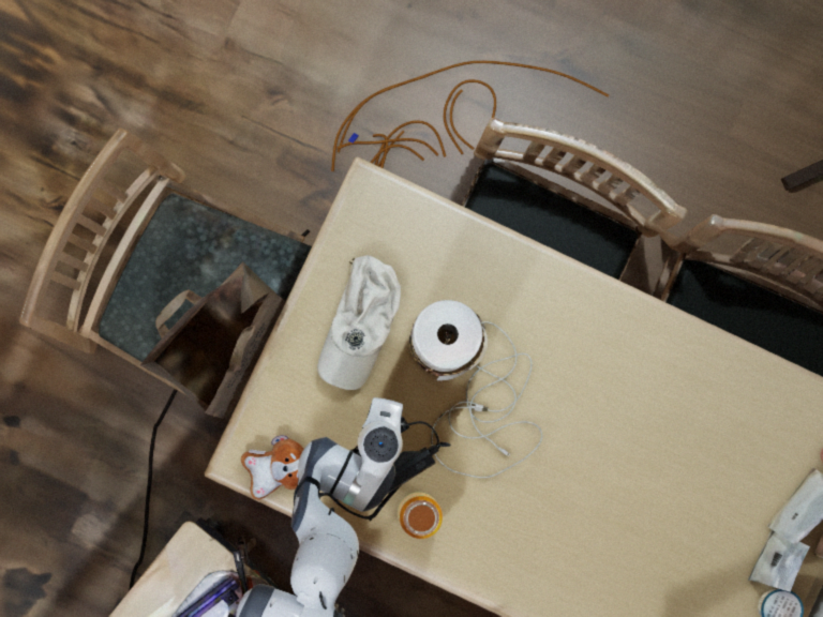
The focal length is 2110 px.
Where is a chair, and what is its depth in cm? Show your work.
Position in the image: (191, 231)
Opposite edges: (114, 353), (209, 196)
Apparent size = √((209 − 114)² + (353 − 196)²) = 184 px
True size ≈ 42.4 cm
Depth = focal length × true size / apparent size = 2110 × 42.4 / 184 = 486.2 cm
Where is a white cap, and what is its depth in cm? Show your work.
Position in the image: (353, 350)
Opposite edges: (341, 387), (381, 262)
Apparent size = √((381 − 341)² + (387 − 262)²) = 131 px
True size ≈ 27.9 cm
Depth = focal length × true size / apparent size = 2110 × 27.9 / 131 = 449.4 cm
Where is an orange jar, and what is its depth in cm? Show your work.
Position in the image: (415, 523)
Opposite edges: (400, 525), (439, 505)
Apparent size = √((439 − 400)² + (525 − 505)²) = 44 px
True size ≈ 8.9 cm
Depth = focal length × true size / apparent size = 2110 × 8.9 / 44 = 426.8 cm
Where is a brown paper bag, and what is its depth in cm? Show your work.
Position in the image: (209, 361)
Opposite edges: (182, 389), (245, 263)
Apparent size = √((245 − 182)² + (389 − 263)²) = 141 px
True size ≈ 31.7 cm
Depth = focal length × true size / apparent size = 2110 × 31.7 / 141 = 474.4 cm
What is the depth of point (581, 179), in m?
4.780
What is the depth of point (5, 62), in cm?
530.6
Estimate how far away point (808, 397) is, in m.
4.561
